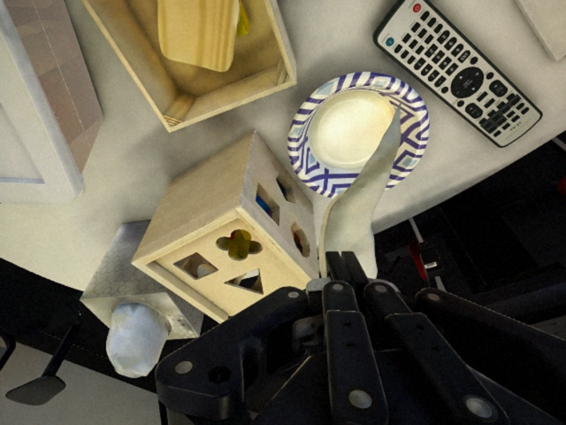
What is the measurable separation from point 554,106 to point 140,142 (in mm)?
476

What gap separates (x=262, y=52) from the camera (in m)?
0.31

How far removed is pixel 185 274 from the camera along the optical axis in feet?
1.12

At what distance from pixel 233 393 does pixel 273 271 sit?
0.26 m

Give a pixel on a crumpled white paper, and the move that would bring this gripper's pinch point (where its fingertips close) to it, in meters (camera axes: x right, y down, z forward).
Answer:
(352, 205), offset (0.008, -0.033, 0.001)

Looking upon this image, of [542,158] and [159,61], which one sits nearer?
[159,61]

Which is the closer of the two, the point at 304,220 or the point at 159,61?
the point at 159,61

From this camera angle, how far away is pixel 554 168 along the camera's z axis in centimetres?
127.9

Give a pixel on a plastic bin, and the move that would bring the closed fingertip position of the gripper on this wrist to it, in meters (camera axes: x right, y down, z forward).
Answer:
[83, 116], offset (-0.225, -0.123, 0.136)

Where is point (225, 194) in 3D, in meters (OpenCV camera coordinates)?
(-0.054, -0.017, 0.289)

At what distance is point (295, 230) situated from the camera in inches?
14.31

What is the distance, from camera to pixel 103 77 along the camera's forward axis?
0.33m

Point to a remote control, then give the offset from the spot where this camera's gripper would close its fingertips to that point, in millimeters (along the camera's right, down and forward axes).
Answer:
(427, 61), offset (107, -172, 125)

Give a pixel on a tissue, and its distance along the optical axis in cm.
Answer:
(143, 340), 34.8 cm

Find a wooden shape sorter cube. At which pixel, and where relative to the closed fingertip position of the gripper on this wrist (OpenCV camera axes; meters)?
[185,205], offset (-0.132, -0.036, 0.158)

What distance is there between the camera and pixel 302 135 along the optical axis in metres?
0.34

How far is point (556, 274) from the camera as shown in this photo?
0.33 metres

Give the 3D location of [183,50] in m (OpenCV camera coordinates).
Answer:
(-0.086, -0.140, 0.270)

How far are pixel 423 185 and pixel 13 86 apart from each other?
42.7 centimetres

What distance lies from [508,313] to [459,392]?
0.37 m

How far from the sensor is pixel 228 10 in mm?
250

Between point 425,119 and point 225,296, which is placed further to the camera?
point 225,296
